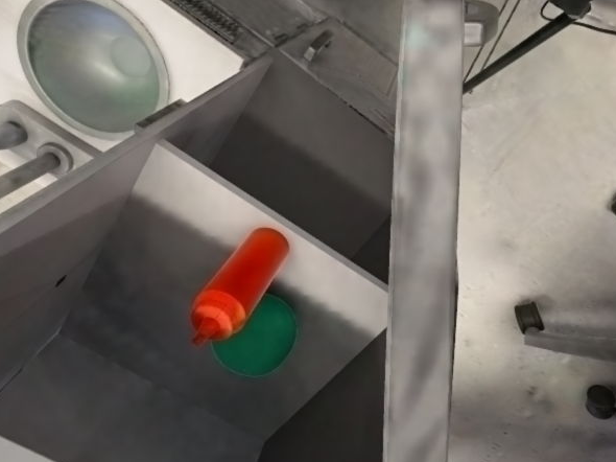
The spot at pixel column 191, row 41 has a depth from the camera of 48.0 cm.
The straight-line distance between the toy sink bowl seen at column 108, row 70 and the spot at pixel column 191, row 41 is 16.3 cm.
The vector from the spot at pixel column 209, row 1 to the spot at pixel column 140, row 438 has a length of 46.7 cm.
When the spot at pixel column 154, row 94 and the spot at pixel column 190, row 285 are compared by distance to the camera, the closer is the spot at pixel column 190, row 285.
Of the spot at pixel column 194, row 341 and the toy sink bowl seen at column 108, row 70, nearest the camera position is the spot at pixel column 194, row 341.
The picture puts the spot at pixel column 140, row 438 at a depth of 49.1 cm.
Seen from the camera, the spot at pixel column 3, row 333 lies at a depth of 36.1 cm.
